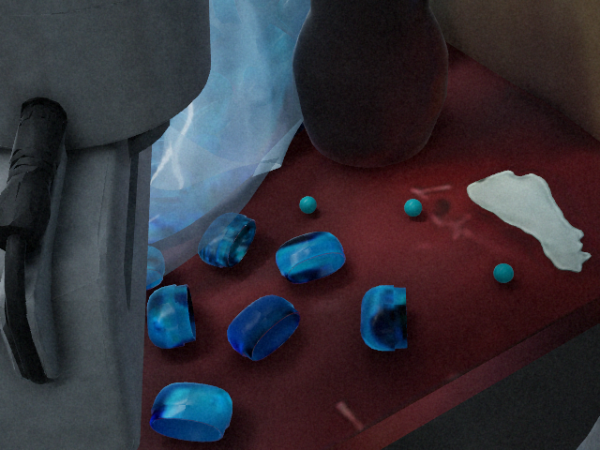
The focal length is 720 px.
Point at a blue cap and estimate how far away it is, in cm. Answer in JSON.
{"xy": [388, 327], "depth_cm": 34.5}
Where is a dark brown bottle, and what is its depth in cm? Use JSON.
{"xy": [367, 120], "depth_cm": 42.0}
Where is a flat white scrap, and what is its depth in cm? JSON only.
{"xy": [529, 192], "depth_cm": 42.9}
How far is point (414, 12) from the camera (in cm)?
39.8
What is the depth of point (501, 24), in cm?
49.1
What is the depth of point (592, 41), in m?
0.429
